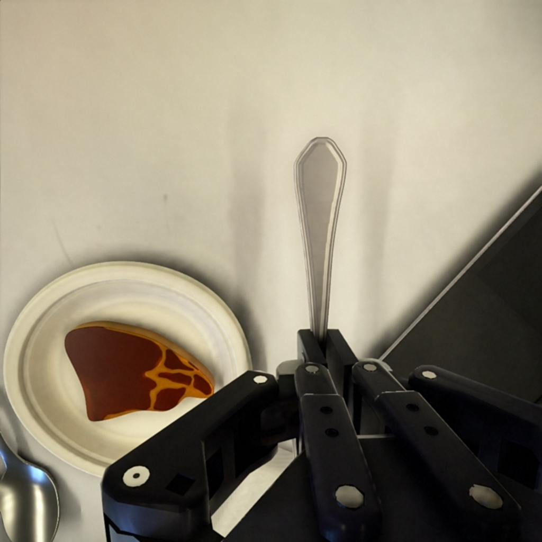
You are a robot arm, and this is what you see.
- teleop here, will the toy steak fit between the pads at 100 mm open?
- Yep.
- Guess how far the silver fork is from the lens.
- 151 mm.
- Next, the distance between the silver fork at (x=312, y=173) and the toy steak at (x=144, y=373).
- 159 mm.
